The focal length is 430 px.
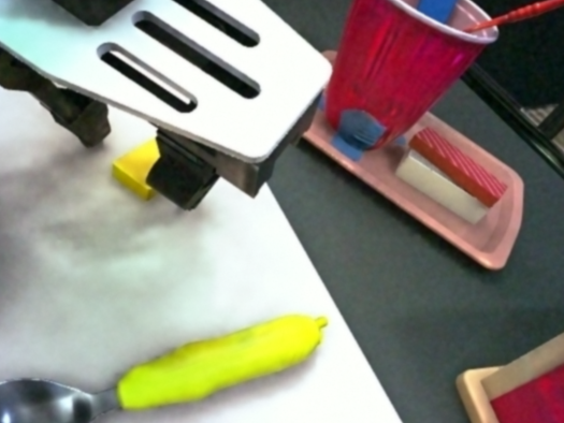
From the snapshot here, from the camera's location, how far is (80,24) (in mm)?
124

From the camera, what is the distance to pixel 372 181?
295 mm

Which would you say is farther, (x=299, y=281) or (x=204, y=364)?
(x=299, y=281)

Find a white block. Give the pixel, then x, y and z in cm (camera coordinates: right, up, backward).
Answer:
[444, 185], at (12.0, 1.9, -31.3)

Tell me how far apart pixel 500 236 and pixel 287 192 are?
16.4 cm

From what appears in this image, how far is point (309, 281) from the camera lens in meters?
0.231

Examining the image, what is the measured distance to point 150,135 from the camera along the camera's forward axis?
259 mm

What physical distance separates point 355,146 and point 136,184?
173 mm

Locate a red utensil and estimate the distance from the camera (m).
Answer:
(522,14), 0.245 m

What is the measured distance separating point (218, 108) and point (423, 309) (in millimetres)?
189

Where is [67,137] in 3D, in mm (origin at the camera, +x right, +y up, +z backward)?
(-115, 40, -236)

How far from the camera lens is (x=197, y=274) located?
209mm

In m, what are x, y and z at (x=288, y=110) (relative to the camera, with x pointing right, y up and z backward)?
(0.002, 0.029, -0.123)

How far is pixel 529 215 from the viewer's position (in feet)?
1.198

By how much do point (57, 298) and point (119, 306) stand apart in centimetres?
2.4

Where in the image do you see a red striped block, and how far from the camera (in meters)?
(439, 151), 0.309 meters

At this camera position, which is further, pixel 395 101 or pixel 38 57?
pixel 395 101

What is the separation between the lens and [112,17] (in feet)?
0.416

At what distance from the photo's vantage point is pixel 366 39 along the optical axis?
0.270 metres

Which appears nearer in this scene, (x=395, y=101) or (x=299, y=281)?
(x=299, y=281)
